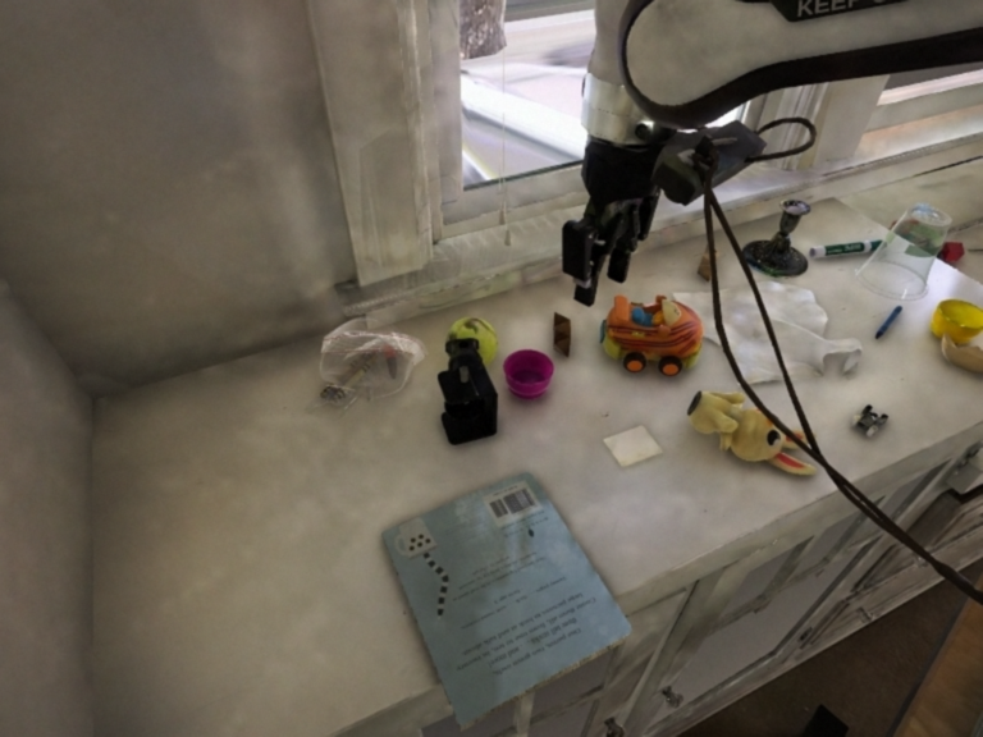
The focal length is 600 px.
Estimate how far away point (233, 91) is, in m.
0.562
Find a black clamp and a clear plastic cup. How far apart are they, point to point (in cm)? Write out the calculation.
Black clamp: pixel (476, 413), depth ≈ 64.2 cm
Clear plastic cup: pixel (899, 278), depth ≈ 82.5 cm
Difference across the image ≈ 59.8 cm
Depth difference = 82.5 - 64.2 = 18.3 cm
Distance = √(difference across the image² + depth difference²) = √(59.8² + 18.3²) = 62.5 cm
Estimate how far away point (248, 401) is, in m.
0.702
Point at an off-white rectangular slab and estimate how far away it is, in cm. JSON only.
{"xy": [627, 443], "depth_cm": 65.7}
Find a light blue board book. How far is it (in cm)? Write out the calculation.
Location: (502, 637)
Edges: (467, 495), (547, 683)
Apparent size = √((547 - 467)² + (683 - 495)²) = 204 px
Real size ≈ 18.2 cm
Depth = focal length · real size / apparent size = 600 · 18.2 / 204 = 53.5 cm
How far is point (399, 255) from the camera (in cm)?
73.8
